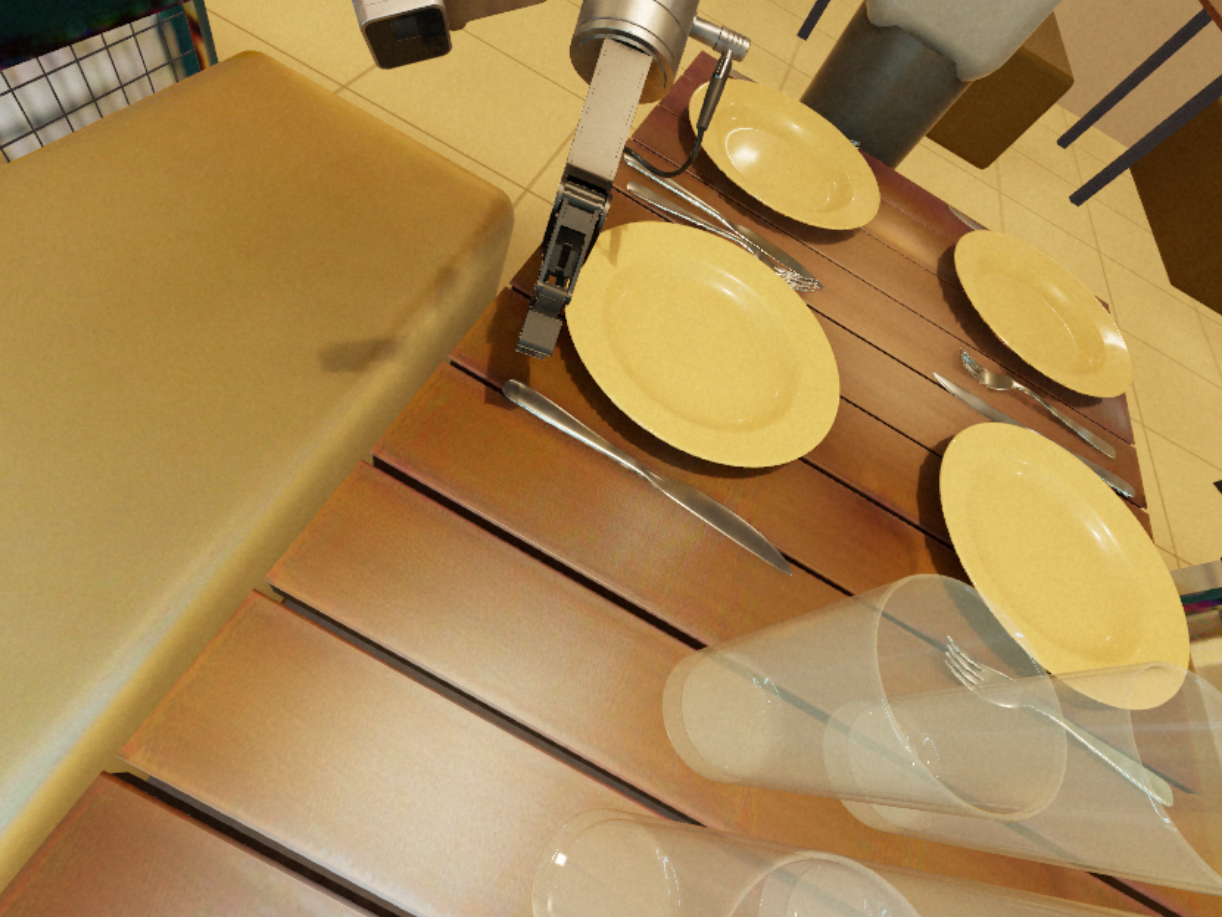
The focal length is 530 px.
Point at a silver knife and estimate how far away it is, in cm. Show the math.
Position in the image: (563, 423)
Opposite edges: (506, 382), (786, 559)
Size in the image = sqrt((786 - 506)^2 + (559 - 382)^2) = 331 px
Actual size: about 21.8 cm
Distance = focal length * actual size / size in the image = 530 * 21.8 / 331 = 34.9 cm
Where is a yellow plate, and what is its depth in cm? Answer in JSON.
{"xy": [708, 305], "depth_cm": 44.0}
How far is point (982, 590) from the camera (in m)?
0.365
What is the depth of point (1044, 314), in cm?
60.2
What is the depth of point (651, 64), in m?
0.266
